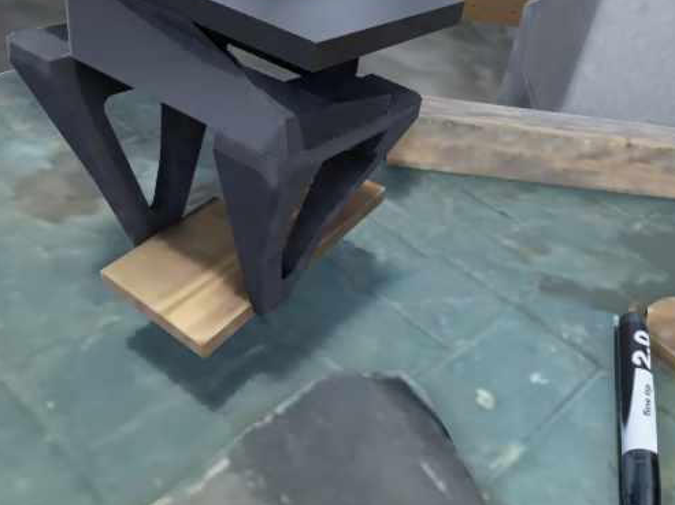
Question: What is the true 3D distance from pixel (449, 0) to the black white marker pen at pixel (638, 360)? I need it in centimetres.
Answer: Around 16.7 centimetres

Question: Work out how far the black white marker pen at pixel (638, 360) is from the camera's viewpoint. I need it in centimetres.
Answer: Around 26.9 centimetres

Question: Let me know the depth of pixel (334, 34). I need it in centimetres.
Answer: Around 14.0 centimetres

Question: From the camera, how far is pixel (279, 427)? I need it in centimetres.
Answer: Around 24.1 centimetres

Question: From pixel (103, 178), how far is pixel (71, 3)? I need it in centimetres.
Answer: Around 5.4 centimetres

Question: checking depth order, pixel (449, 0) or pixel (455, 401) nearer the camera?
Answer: Pixel (449, 0)

